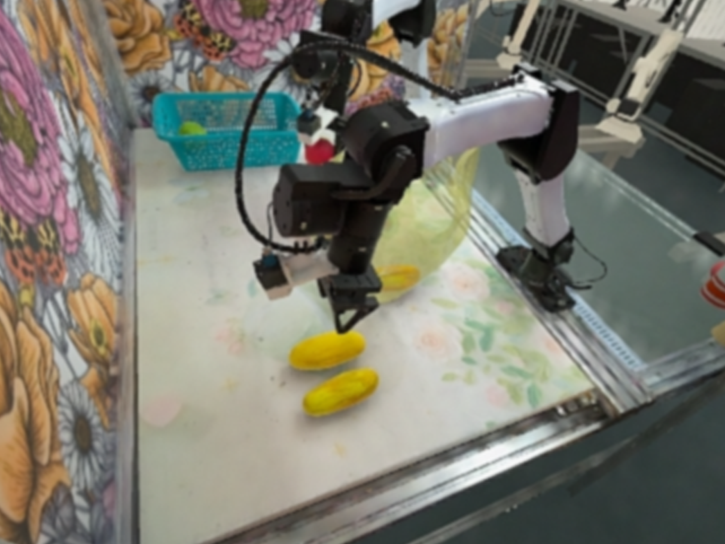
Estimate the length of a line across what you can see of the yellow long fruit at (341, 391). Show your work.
Actual size ≈ 11.7 cm
Endpoints: (303, 407), (378, 377)
Apparent size = √((378 - 303)² + (407 - 377)²) = 81 px
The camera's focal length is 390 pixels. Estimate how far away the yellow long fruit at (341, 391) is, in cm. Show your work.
Depth = focal length × actual size / apparent size = 390 × 11.7 / 81 = 56.3 cm
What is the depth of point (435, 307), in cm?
76.4
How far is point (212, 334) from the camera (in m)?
0.65
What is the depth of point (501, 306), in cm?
79.3
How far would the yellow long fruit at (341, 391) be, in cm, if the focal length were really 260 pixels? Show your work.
Depth = focal length × actual size / apparent size = 260 × 11.7 / 81 = 37.6 cm
